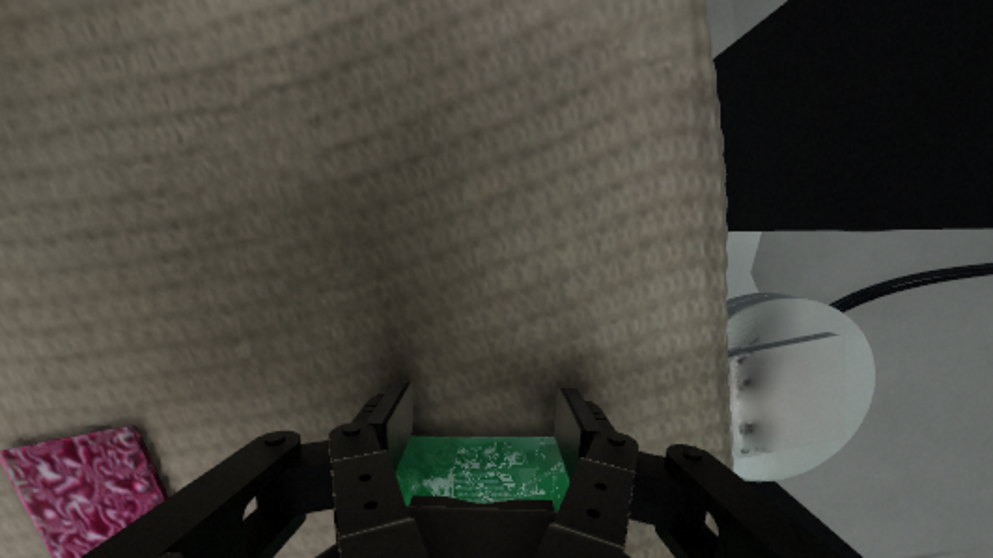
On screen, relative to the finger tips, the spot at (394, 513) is lower.
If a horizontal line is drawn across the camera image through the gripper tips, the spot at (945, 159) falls above it.
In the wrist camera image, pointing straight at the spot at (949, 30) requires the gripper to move up.
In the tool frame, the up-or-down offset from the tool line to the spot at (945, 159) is 9.9 centimeters up.
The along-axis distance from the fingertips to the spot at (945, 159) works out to 4.4 centimeters.
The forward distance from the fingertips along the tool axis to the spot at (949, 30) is 4.7 centimeters.
